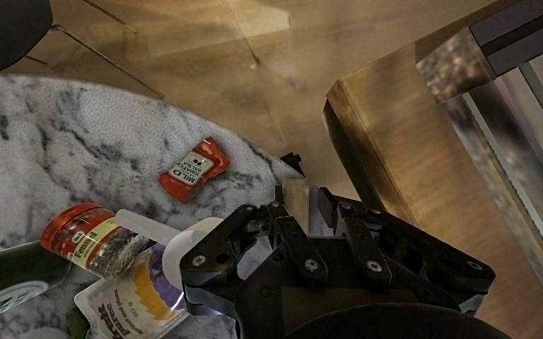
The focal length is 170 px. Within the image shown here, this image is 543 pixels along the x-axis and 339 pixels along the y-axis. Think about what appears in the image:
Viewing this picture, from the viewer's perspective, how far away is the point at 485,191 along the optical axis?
13.2 centimetres

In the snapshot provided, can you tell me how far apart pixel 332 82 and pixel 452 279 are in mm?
1082

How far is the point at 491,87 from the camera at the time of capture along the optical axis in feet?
0.345

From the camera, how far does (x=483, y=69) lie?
0.337ft

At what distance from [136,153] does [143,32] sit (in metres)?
1.218

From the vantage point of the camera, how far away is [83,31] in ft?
3.074

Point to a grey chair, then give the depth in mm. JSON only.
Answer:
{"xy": [31, 22], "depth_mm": 474}

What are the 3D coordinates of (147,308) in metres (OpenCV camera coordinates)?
(-0.107, 0.120, 0.146)

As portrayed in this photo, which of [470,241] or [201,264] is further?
[470,241]

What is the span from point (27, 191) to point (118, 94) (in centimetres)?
13.4

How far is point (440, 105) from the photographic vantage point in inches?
5.29

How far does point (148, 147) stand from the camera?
7.03 inches

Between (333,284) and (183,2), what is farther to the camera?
(183,2)

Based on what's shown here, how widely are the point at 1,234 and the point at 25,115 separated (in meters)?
0.122

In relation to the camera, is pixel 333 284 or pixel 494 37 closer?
pixel 333 284

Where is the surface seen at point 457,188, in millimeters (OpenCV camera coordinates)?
(144, 15, 131)

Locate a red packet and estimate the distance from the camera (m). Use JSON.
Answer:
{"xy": [194, 174], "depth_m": 0.168}

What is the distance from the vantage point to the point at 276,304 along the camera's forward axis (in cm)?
5.9

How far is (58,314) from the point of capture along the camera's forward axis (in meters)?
0.167

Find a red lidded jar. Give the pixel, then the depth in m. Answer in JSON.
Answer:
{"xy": [102, 248], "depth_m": 0.132}
